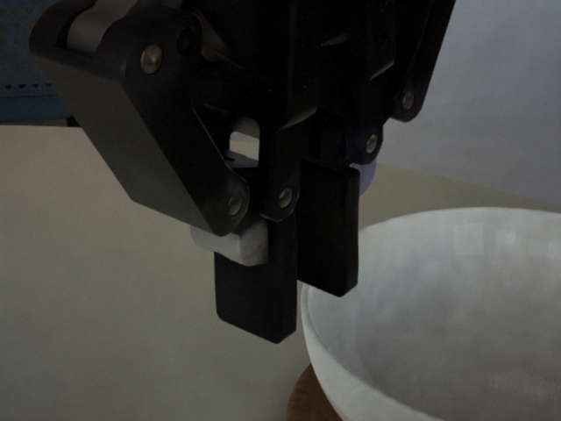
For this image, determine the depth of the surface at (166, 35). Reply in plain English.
The depth of the surface at (166, 35) is 23.8 cm.
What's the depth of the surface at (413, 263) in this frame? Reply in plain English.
The camera's distance to the surface at (413, 263) comes out to 53.7 cm.
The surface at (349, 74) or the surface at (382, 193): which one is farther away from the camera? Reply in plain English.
When the surface at (349, 74) and the surface at (382, 193) are compared by camera distance, the farther is the surface at (382, 193).
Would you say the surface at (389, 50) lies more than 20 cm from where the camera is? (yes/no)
Yes
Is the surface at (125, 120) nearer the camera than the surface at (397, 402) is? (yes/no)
Yes
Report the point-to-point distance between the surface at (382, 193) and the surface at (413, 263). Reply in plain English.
As the crow flies, the surface at (382, 193) to the surface at (413, 263) is 18.1 cm.
